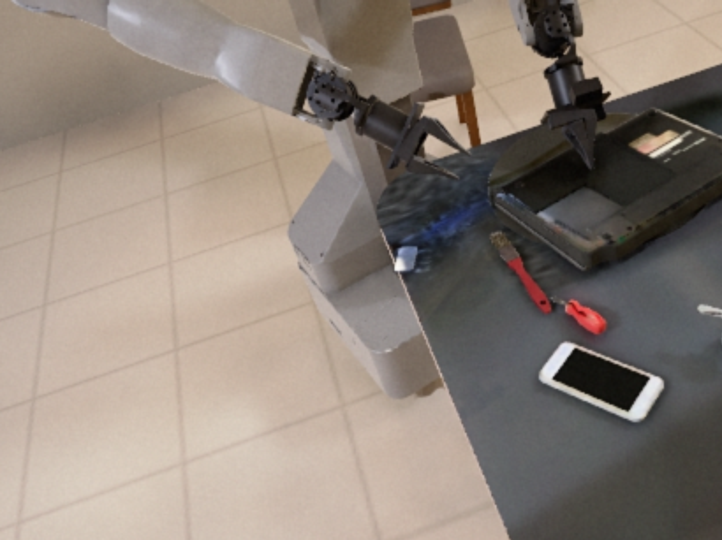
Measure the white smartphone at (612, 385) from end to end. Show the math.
Real size ≈ 14.6 cm
Opposite edges: (548, 360), (653, 402)
Apparent size = √((653 − 548)² + (402 − 360)²) = 113 px
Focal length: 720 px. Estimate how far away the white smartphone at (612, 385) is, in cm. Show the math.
Distance = focal length × real size ÷ apparent size = 720 × 14.6 ÷ 113 = 93.0 cm
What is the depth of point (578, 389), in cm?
90.8
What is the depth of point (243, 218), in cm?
263.9
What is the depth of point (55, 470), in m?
2.00
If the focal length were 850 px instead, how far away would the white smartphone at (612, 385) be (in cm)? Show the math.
Distance = focal length × real size ÷ apparent size = 850 × 14.6 ÷ 113 = 109.8 cm
